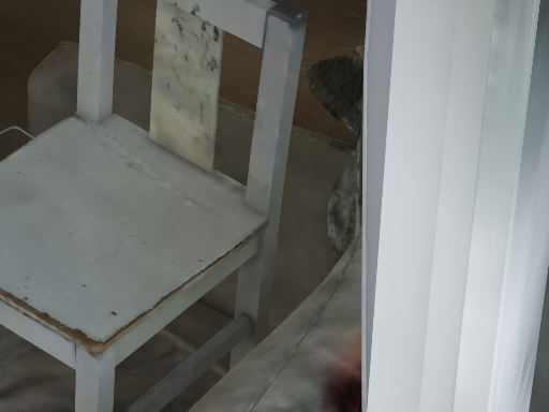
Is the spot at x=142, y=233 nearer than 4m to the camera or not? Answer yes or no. yes
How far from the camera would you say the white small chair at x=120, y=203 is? 2.17m or so.
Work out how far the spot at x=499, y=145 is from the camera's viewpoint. The spot at x=499, y=145 sits about 0.98m away.
